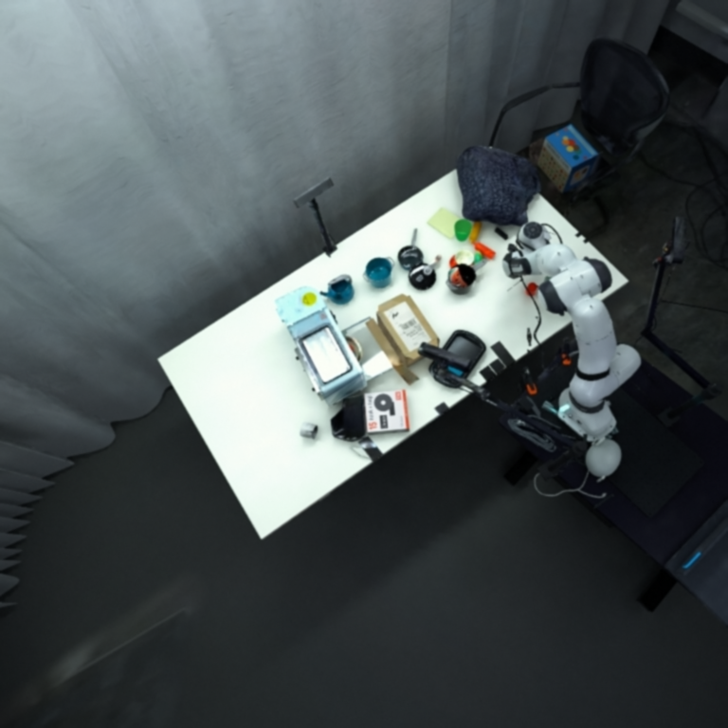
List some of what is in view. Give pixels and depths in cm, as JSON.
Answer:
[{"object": "brown cardboard box", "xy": [408, 318], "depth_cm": 220.6}, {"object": "black pot lid", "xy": [423, 274], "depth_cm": 236.1}, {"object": "light blue toy oven", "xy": [342, 368], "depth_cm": 206.9}, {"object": "yellow green rectangular slab", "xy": [445, 227], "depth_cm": 246.2}, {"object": "office chair", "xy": [632, 109], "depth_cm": 266.4}]

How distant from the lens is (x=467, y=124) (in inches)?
111.57

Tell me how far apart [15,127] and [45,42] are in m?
0.252

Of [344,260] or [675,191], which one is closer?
[344,260]

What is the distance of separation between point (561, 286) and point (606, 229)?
1.913 m

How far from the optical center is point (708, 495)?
77.76 inches

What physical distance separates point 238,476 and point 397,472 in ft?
3.246

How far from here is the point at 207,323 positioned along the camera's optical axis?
2.832 m

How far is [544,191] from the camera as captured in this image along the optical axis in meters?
2.937

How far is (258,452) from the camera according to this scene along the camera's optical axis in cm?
219.2

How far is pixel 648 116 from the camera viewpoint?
258.0 centimetres

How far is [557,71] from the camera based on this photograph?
10.201 ft

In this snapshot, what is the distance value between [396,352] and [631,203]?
2040 mm

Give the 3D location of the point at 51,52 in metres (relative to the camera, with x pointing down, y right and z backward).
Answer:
(-0.817, -0.819, -1.427)

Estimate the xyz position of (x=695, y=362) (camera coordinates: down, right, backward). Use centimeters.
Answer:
(-0.8, 178.3, -292.9)

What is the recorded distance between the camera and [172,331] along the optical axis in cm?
271.0

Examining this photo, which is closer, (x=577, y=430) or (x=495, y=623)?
(x=577, y=430)

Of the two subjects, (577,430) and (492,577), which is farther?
(492,577)
